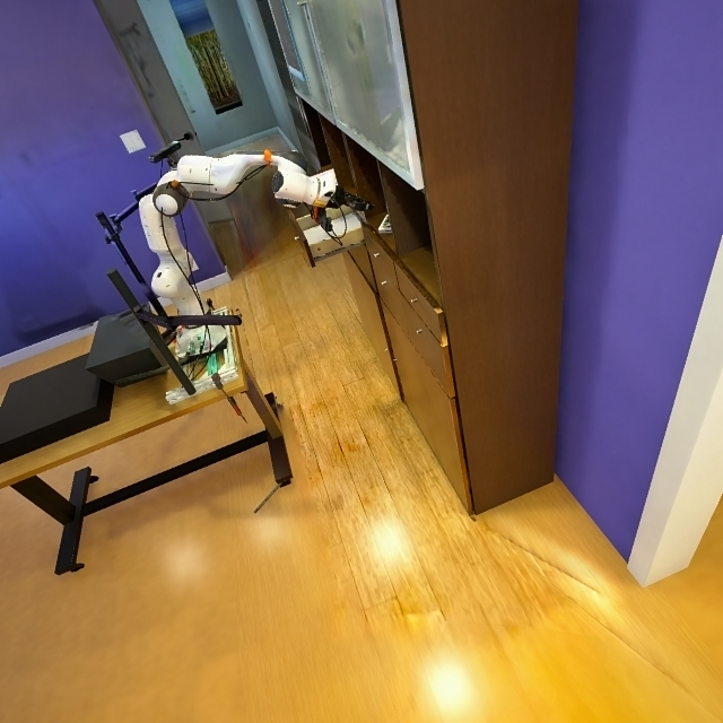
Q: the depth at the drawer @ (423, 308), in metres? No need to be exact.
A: 1.5 m.
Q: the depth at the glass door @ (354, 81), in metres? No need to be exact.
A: 1.2 m.
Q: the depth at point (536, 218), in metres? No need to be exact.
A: 1.2 m.
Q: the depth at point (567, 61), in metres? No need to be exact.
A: 1.0 m.
